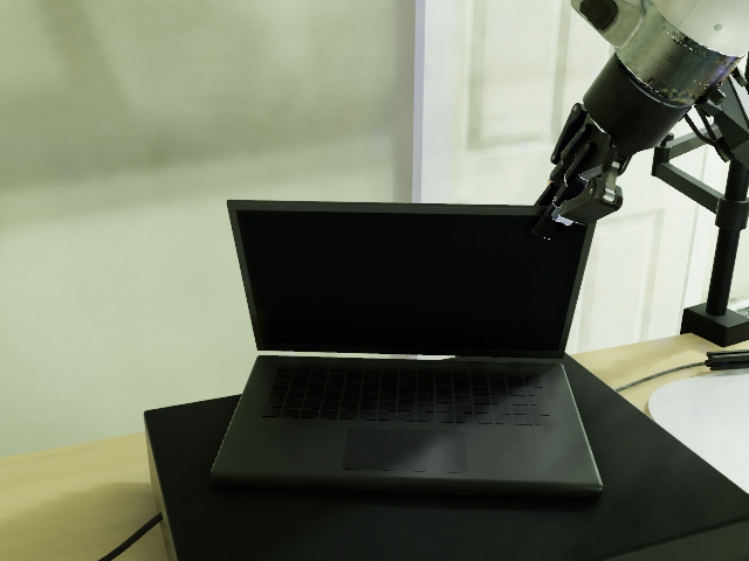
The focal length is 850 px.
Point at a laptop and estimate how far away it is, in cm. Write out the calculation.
Location: (434, 250)
Opposite edges: (241, 273), (581, 282)
Size in pixels = √((581 − 241)² + (282 − 273)²) = 340 px
Real size ≈ 33.8 cm
Depth = focal length × real size ÷ size in pixels = 850 × 33.8 ÷ 340 = 84.5 cm
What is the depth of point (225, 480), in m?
0.738
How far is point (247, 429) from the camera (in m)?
0.801
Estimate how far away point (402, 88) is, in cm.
175.5
